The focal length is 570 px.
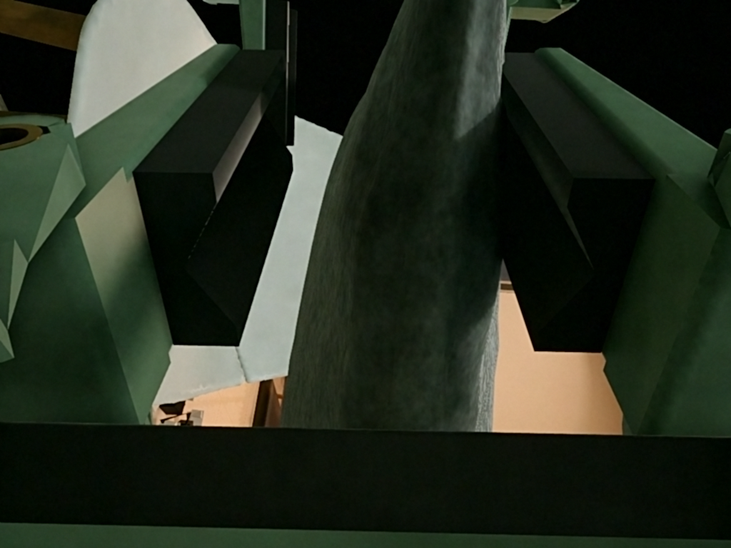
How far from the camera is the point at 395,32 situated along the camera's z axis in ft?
0.285

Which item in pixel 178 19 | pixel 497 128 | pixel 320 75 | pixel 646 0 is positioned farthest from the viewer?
pixel 320 75

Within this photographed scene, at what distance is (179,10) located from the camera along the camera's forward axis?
0.624 meters

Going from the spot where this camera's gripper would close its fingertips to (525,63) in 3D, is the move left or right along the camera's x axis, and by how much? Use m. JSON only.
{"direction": "right", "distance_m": 0.021}

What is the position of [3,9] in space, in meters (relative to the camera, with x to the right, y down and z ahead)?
(-0.355, -0.259, 0.559)

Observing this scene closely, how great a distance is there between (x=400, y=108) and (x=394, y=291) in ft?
0.079

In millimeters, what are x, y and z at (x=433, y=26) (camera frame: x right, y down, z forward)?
(8, -30, 68)

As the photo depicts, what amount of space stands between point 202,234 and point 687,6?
94.5 cm

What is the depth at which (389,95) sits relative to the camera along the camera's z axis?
0.086 metres

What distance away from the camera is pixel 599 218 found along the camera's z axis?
5.5 cm

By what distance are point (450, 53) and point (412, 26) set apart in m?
0.012

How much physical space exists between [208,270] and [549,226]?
1.62 inches

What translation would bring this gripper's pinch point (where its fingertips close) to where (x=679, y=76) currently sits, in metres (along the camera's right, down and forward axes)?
(0.478, -0.275, 0.775)

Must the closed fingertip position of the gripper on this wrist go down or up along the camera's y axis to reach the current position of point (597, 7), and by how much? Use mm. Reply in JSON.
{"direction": "up", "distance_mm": 349}

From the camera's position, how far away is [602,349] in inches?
2.51

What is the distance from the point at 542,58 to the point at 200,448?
84 millimetres

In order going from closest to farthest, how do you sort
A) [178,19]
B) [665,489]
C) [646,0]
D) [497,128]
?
[665,489]
[497,128]
[178,19]
[646,0]

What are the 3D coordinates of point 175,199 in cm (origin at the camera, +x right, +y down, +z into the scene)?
(-1.8, -0.7, 5.4)

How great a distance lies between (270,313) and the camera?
892 mm

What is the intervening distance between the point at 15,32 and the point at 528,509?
2.302 feet

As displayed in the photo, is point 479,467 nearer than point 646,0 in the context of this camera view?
Yes

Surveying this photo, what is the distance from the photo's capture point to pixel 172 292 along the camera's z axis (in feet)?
0.199

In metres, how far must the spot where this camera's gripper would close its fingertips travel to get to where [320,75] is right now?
0.863

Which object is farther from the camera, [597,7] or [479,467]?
[597,7]

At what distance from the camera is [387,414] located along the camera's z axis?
7.7cm

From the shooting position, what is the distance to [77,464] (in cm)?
2.5

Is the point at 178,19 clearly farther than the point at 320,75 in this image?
No
